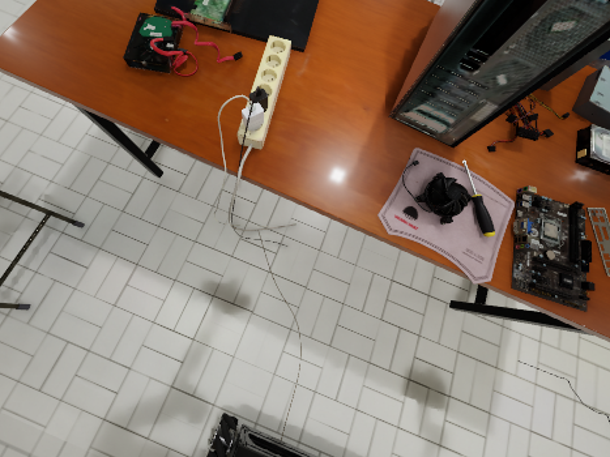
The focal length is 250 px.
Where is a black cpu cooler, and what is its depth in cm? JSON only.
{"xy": [444, 201], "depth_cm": 54.2}
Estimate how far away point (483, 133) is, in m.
0.644
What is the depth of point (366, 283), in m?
1.267
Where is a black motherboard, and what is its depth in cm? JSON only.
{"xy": [553, 235], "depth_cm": 57.3}
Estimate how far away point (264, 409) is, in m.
1.097
